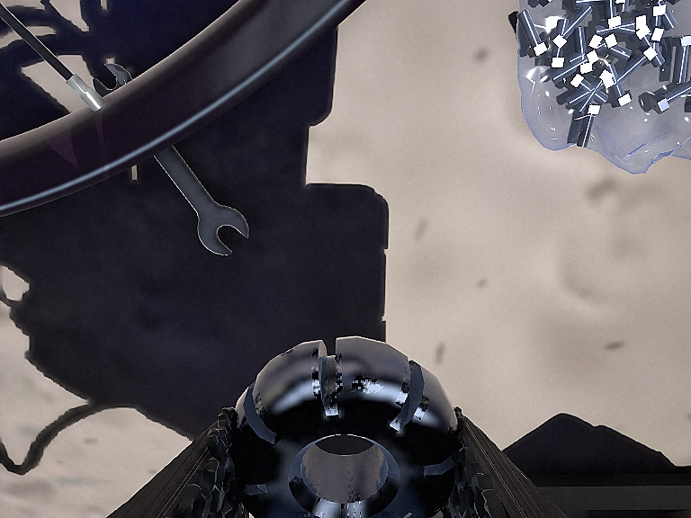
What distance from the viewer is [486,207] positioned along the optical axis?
0.159 m

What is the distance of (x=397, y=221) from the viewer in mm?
163

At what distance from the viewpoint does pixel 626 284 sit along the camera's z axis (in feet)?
0.544

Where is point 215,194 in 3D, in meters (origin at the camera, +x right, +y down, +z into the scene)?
(-0.042, -0.021, 0.164)

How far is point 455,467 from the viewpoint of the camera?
8.4 centimetres

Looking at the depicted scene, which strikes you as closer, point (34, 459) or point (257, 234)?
point (257, 234)

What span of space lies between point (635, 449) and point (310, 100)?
0.173m

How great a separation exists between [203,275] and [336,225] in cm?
5.0

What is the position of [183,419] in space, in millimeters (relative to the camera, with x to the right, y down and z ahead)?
(-64, 64, 203)

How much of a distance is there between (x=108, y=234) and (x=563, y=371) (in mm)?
164

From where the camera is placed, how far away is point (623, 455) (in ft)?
0.637

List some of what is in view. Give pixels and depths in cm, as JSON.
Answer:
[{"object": "bicycle wheel", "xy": [238, 50], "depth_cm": 10.5}, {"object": "notched metal ring", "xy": [277, 406], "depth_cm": 7.8}, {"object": "open-ended spanner", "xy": [213, 210], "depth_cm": 16.1}]

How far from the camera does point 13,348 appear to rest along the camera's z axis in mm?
195

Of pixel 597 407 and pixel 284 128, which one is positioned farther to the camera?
pixel 597 407

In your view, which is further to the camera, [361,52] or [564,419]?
[564,419]

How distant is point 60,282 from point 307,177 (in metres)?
0.098

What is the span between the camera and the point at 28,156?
0.127 metres

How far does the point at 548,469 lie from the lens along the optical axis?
7.86 inches
